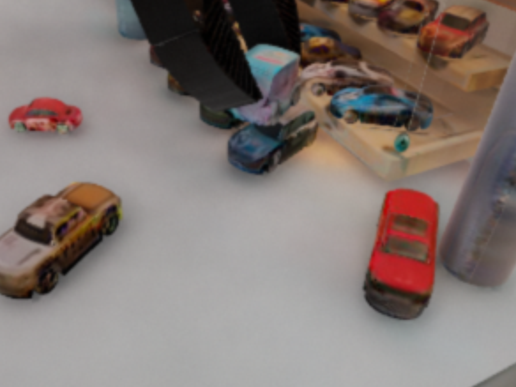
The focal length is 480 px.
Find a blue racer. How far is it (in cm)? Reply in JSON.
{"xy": [366, 101], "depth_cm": 30.1}
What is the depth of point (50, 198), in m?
0.21
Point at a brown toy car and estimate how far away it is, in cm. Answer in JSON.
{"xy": [87, 214], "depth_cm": 21.5}
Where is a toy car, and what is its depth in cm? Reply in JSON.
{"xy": [283, 140], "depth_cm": 28.2}
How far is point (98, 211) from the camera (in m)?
0.22
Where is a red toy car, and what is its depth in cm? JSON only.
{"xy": [394, 253], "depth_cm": 21.1}
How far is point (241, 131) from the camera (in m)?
0.29
